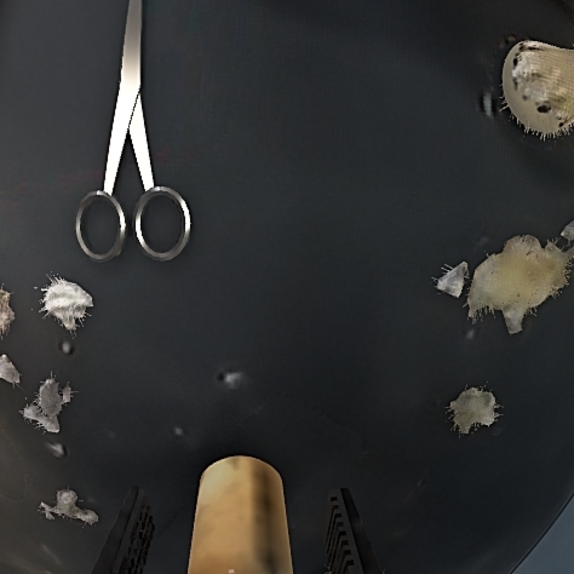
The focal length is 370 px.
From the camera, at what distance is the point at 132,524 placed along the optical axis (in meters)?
0.093

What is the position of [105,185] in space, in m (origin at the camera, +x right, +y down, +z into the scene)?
(-0.069, -0.040, 0.129)

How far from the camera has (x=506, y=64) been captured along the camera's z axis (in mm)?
127

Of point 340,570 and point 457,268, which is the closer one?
point 340,570

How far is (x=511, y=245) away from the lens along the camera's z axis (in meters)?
0.153

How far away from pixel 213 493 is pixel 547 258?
19.1 cm

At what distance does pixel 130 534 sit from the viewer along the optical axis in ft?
0.293

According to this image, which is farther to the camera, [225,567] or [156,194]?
[156,194]

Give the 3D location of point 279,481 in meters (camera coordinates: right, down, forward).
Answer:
(-0.002, 0.092, 0.161)

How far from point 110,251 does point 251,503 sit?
117mm

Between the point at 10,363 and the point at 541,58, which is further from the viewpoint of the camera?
the point at 10,363

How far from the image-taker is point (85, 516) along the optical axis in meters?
0.165

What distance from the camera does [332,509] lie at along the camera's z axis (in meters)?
0.110

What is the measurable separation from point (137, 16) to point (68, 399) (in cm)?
17.4

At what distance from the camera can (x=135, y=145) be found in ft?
0.420

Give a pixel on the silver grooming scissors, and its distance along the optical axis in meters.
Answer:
(127, 79), 0.120 meters

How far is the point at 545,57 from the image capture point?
0.112 meters
